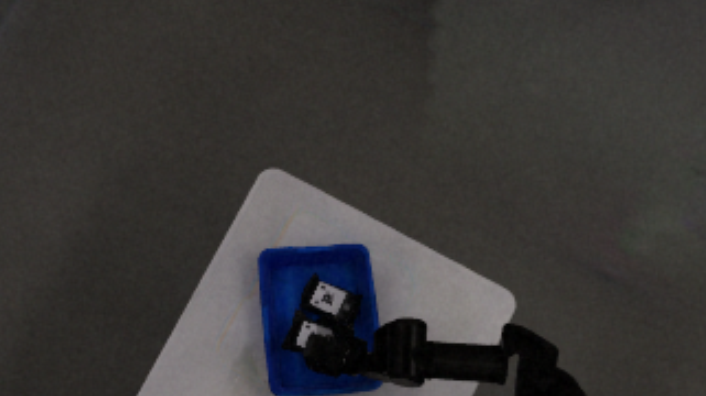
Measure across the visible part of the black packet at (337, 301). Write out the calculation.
Physical span ≈ 12.8 cm
Opposite edges: (303, 290), (360, 309)
Span in the image = √((360 − 303)² + (309 − 290)²) = 60 px
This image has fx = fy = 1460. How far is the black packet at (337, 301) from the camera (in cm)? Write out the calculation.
Depth = focal length × physical span ÷ span in the image = 1460 × 12.8 ÷ 60 = 311.5 cm
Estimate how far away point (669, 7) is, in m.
4.310
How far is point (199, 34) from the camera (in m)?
3.994
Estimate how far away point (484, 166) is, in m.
4.107
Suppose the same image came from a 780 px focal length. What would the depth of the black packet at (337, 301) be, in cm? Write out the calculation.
Depth = focal length × physical span ÷ span in the image = 780 × 12.8 ÷ 60 = 166.4 cm
